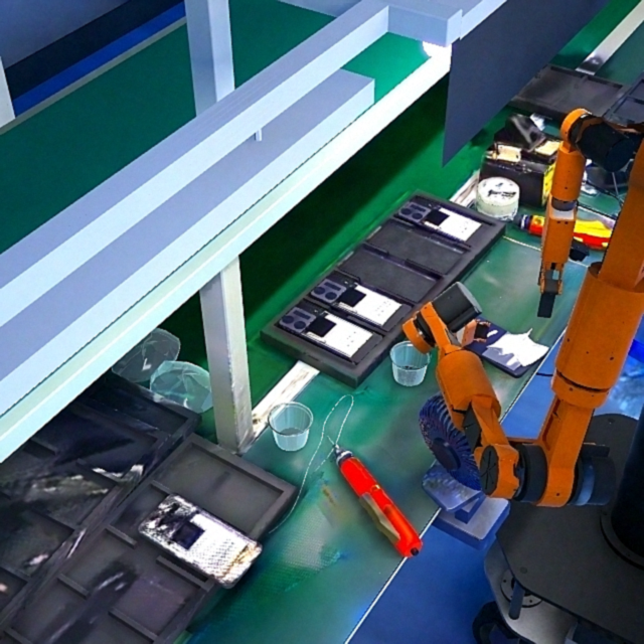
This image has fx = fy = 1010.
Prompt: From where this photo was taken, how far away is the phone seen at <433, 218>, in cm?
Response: approx. 189 cm

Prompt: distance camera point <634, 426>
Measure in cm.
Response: approx. 196 cm

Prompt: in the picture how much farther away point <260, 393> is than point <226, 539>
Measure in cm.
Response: approx. 25 cm

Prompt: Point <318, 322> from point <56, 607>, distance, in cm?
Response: approx. 63 cm

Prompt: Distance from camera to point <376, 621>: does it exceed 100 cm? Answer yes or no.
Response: yes

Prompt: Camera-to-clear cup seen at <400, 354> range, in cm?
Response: approx. 162 cm

